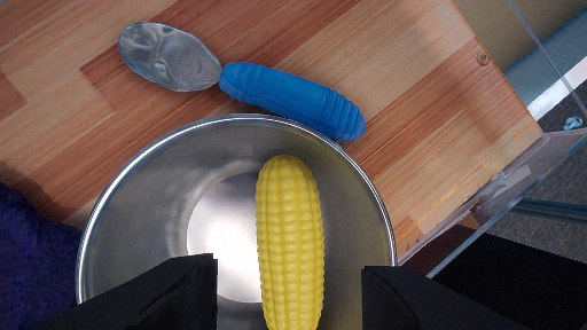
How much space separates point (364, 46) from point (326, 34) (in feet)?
0.077

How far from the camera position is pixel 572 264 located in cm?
30.4

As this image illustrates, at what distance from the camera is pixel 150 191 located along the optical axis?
0.105 m

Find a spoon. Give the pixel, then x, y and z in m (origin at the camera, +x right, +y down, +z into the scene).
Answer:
[276,89], at (-0.008, -0.037, 0.116)

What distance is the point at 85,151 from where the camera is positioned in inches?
4.92

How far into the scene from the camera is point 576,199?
0.749 meters

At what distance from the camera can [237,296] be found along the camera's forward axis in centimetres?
13.1

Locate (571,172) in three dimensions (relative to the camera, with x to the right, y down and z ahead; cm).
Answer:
(87.7, 2.3, 74.8)

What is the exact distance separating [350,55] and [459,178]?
0.100 meters

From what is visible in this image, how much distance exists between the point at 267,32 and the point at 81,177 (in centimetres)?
12.7

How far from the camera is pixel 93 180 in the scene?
12.5 cm

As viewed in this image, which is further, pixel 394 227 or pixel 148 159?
pixel 394 227

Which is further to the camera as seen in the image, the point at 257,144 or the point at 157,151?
the point at 257,144

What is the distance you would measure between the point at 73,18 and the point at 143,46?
0.135 ft

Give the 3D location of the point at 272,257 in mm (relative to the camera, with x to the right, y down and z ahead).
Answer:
(-9, 40, 102)

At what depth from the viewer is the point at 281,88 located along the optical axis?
116mm

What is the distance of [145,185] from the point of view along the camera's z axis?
0.321ft
